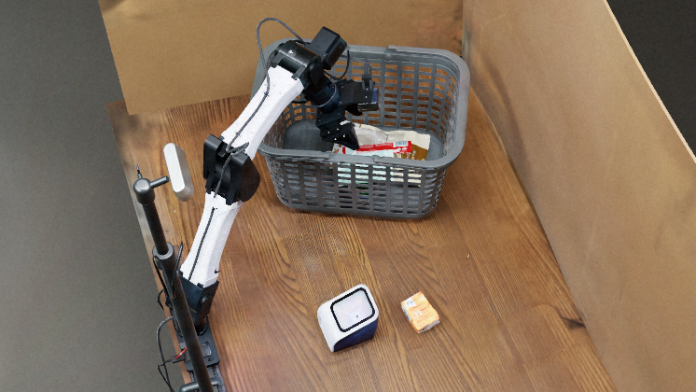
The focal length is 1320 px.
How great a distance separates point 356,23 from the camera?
9.634ft

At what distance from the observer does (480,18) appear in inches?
111.85

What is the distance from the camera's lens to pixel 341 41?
257.1 cm

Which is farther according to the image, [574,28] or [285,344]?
[285,344]

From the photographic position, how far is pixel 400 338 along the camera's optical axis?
270.0 centimetres

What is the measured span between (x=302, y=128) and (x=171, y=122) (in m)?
0.306

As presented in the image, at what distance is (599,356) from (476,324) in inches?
10.06

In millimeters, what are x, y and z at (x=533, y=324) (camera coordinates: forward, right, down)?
(2712, 380, 263)

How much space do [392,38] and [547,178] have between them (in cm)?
53.0

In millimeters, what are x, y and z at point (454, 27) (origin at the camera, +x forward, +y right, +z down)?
(3019, 244, -384)

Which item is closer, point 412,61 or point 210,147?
point 210,147

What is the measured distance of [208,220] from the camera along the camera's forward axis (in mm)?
2513

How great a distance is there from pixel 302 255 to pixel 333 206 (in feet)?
0.415

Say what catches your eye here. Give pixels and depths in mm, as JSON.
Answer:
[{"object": "white barcode scanner", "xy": [359, 307], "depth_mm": 2687}, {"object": "orange tissue pack", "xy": [424, 309], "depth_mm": 2706}, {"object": "black cable", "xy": [174, 278], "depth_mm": 1799}, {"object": "grey plastic basket", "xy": [398, 201], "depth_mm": 2853}]

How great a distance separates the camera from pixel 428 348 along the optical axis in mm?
2686

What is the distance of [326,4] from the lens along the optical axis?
2.862 meters

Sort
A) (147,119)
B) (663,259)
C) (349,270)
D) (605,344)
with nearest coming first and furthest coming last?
(663,259)
(605,344)
(349,270)
(147,119)

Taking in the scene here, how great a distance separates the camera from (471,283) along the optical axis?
9.083ft
